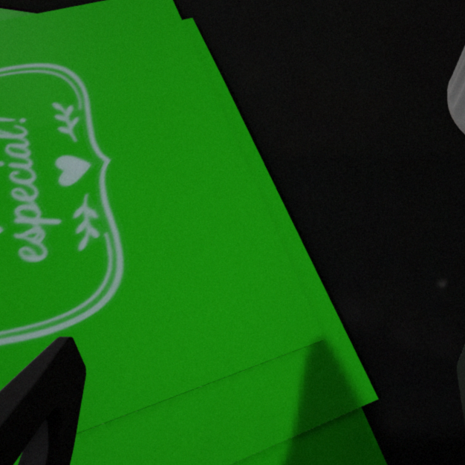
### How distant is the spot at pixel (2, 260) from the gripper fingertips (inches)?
approximately 8.4 inches

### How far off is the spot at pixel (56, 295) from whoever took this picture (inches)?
approximately 10.5 inches

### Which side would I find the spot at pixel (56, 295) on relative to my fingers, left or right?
left

